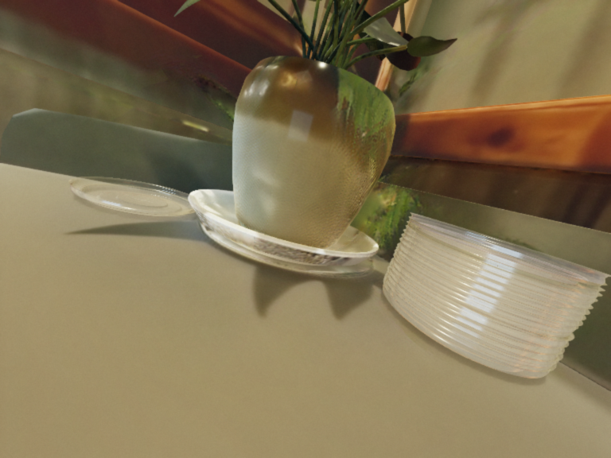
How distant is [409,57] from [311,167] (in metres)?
0.16

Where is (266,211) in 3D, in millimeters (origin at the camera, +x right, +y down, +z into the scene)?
(-29, -13, 173)

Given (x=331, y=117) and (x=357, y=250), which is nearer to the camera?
(x=331, y=117)

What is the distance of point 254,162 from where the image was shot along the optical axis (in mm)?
165

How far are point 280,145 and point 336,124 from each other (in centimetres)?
3.7

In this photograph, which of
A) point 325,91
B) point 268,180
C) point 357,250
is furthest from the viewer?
point 357,250

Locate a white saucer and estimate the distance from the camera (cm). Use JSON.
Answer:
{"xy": [212, 207], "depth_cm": 22.2}

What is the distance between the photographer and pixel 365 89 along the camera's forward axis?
0.493 feet

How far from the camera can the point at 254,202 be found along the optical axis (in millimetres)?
175

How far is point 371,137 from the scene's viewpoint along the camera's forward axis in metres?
0.16

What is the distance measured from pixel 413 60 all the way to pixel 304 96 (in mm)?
151

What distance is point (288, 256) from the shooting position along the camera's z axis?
0.496 feet

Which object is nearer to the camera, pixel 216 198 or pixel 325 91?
pixel 325 91

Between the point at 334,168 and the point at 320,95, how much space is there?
0.04 m

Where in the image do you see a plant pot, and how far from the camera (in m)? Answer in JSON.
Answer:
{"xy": [323, 136], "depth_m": 0.148}

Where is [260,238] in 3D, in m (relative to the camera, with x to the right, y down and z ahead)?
(-0.027, 0.006, 0.142)

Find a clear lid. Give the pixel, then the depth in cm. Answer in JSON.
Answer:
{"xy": [166, 205], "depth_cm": 21.2}

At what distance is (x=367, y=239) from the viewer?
0.24 m

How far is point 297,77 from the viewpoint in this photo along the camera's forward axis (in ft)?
0.47

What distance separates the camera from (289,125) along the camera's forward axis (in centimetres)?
14.7
